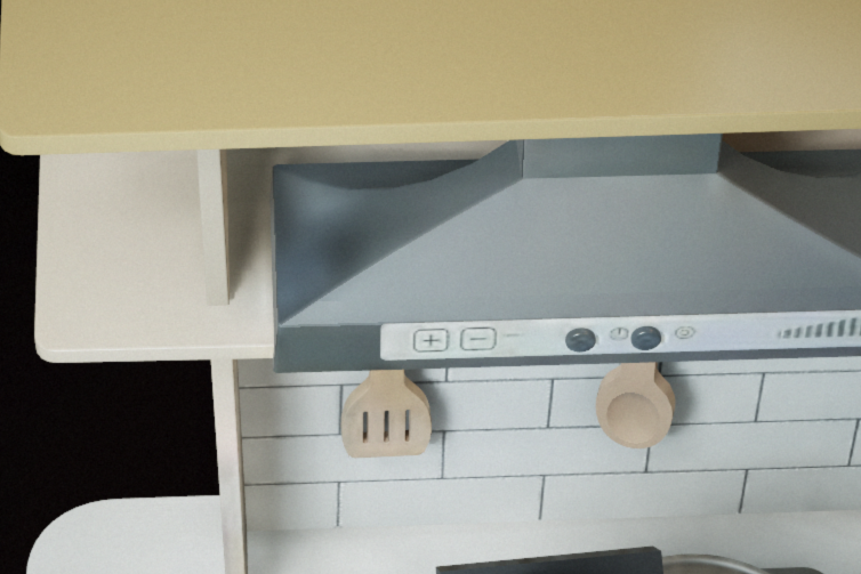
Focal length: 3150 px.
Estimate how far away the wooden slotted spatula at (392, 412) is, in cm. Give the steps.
Actual size ≈ 4.1 cm
Edges: (341, 415), (430, 411)
Size in pixels = √((430 - 341)² + (415 - 411)²) = 89 px
Distance = focal length · actual size / size in pixels = 3150 · 4.1 / 89 = 145.1 cm
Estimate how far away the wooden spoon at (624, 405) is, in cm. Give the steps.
Actual size ≈ 3.7 cm
Edges: (596, 405), (674, 405)
Size in pixels = 674 - 596 = 78 px
Distance = focal length · actual size / size in pixels = 3150 · 3.7 / 78 = 149.4 cm
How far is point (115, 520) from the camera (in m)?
1.55
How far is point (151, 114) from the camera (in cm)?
118.1
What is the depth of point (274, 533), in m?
1.55
